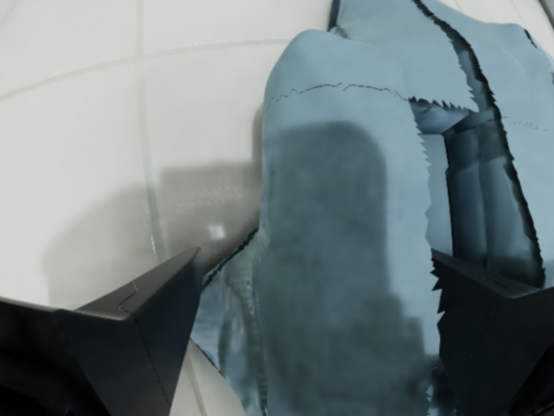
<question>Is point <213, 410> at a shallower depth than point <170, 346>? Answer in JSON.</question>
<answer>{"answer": false}</answer>
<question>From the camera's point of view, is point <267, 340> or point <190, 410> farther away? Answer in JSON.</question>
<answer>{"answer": "point <190, 410>"}</answer>
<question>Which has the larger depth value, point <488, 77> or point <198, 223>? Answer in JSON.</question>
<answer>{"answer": "point <198, 223>"}</answer>
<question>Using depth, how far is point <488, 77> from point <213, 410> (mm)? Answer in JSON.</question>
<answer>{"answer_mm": 182}</answer>
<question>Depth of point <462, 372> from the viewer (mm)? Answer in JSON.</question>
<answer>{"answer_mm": 70}</answer>
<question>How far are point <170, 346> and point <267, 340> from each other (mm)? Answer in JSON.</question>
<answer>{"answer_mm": 27}</answer>
